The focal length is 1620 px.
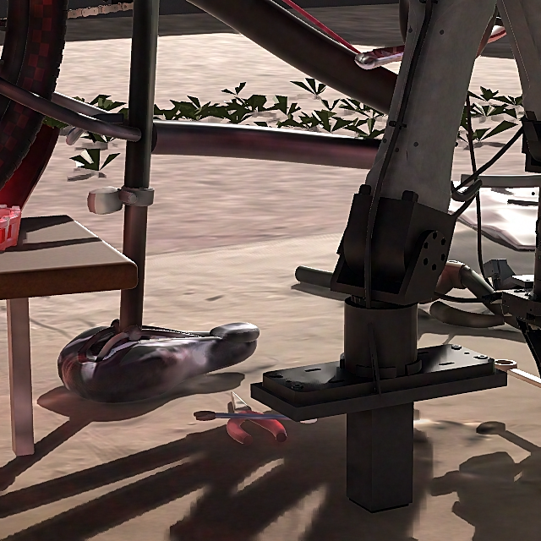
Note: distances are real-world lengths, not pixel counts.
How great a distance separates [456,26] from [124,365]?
552mm

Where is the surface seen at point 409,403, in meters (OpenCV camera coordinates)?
(0.119, 0.114, 1.383)

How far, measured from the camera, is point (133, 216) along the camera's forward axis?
1.726m

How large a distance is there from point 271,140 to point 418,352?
18.10 inches

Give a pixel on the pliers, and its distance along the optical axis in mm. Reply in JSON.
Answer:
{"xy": [233, 430], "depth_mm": 1579}

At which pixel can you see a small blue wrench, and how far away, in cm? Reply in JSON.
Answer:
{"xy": [206, 417], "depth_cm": 160.4}

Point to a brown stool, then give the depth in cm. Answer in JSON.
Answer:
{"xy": [82, 264], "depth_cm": 126.1}

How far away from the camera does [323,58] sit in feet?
6.060

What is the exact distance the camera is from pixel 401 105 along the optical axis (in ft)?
4.467

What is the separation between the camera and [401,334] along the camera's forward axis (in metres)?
1.353

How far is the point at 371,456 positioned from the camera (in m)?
1.374

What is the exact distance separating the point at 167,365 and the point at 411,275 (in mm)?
457

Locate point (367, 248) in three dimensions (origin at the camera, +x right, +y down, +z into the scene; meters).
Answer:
(0.081, -0.018, 1.354)

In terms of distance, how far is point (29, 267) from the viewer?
1250 mm

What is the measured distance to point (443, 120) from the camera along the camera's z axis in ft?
4.478

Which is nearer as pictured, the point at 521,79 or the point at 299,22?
the point at 521,79

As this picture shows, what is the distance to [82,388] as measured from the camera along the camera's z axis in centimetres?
170.9

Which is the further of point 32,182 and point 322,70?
point 322,70

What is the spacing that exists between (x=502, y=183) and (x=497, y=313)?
0.962 meters
